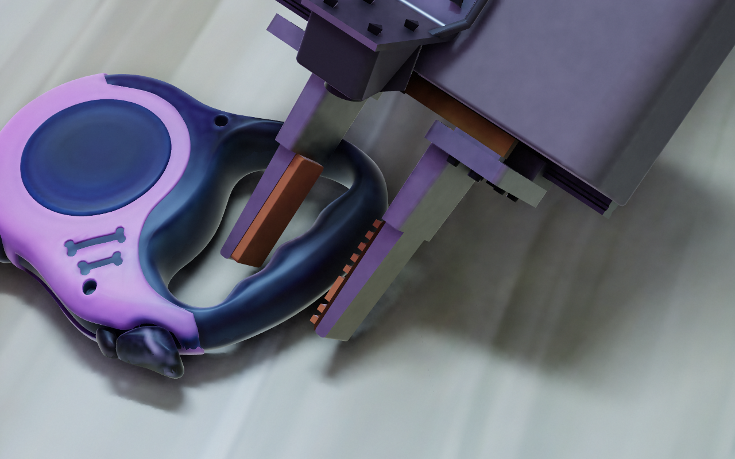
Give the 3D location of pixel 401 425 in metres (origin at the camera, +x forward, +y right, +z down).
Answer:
(0.349, 0.010, 0.058)

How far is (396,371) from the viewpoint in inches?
14.16

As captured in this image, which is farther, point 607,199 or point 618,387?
point 618,387

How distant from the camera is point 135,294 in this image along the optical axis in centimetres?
34.6

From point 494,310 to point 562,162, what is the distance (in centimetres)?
7.9

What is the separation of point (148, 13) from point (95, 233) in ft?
0.434

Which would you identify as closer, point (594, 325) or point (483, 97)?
point (483, 97)

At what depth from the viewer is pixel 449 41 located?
32.3 centimetres

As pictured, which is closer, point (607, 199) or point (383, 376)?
point (607, 199)

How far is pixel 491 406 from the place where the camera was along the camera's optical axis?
35.1 cm

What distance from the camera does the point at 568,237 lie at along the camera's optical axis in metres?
0.387

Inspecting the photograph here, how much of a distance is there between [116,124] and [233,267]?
0.197ft

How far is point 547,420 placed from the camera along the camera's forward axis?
34.8 centimetres

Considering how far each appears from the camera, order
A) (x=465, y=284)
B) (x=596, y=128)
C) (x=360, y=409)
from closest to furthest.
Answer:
1. (x=596, y=128)
2. (x=360, y=409)
3. (x=465, y=284)

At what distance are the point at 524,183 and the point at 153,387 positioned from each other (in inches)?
5.08

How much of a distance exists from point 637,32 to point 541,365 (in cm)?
10.9

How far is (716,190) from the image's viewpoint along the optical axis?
395 millimetres

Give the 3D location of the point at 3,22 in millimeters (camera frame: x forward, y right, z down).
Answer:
(460, -142, -81)

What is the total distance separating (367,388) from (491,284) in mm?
54

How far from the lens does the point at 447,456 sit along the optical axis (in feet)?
1.123

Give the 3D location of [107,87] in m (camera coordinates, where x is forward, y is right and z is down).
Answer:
(0.395, -0.087, -0.048)

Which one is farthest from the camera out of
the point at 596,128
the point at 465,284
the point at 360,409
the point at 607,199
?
the point at 465,284

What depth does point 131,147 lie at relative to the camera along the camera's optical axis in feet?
1.240
